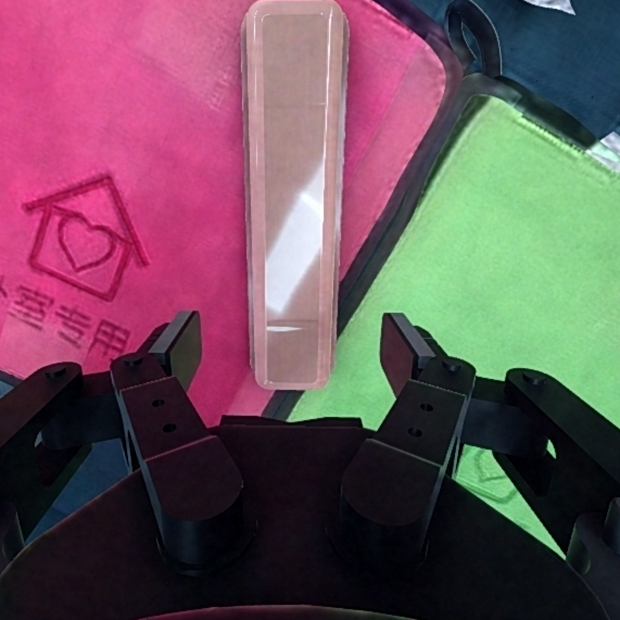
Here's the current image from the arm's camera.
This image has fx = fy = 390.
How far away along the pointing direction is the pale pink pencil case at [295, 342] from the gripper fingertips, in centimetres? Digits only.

5.2

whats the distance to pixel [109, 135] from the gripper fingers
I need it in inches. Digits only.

5.8

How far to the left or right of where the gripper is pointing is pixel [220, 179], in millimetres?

39 left

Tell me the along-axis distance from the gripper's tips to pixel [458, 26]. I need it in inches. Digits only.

3.0

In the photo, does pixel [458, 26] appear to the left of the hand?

nope

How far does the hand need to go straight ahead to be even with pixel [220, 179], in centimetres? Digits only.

7.9

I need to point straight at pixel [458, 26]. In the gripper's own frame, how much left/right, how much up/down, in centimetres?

8.0 right, 12.7 up

